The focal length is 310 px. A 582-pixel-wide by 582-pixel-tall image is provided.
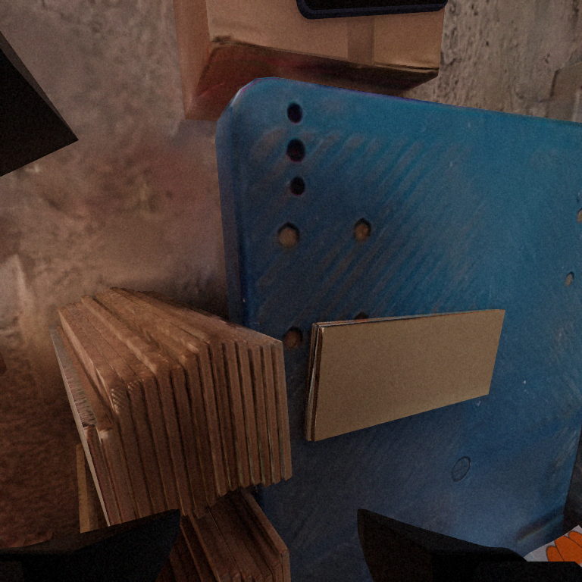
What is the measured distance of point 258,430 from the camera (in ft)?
0.699

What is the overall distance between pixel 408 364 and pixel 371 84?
27.0 cm

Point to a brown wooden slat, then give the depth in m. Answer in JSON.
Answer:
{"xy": [158, 435], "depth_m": 0.184}

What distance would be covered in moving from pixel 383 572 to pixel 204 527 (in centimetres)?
18.4

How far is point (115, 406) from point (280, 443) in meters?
0.113

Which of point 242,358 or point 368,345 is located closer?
point 242,358

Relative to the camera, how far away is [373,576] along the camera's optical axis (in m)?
0.129

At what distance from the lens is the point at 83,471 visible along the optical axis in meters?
0.344

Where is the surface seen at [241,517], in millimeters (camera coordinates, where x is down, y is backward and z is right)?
(199, -275, -44)

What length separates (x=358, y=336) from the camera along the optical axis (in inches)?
10.99

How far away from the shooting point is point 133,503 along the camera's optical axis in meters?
0.205

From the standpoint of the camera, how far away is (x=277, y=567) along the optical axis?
0.765 ft

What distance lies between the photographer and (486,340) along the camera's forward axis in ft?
1.189

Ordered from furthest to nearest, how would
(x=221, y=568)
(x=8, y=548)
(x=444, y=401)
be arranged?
(x=444, y=401) → (x=221, y=568) → (x=8, y=548)

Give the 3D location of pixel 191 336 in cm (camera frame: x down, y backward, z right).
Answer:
(2.9, -20.3, -6.5)

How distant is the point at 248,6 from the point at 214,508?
0.390 m

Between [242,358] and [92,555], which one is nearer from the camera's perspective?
[92,555]

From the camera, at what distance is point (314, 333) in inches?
10.56
